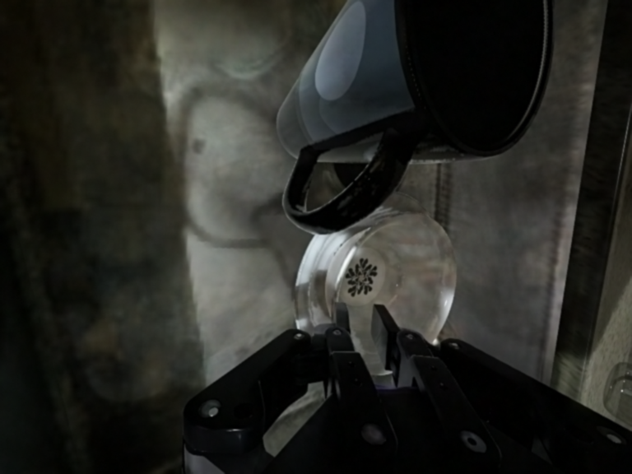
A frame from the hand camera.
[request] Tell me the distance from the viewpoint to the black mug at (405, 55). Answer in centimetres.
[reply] 7.4
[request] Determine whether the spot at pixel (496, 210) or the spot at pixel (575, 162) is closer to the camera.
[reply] spot at pixel (575, 162)
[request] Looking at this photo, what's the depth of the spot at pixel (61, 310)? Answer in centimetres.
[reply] 16.7
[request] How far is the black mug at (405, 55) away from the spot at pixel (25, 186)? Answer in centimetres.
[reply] 21.7
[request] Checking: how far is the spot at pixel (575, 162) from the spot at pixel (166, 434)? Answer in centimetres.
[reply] 41.4
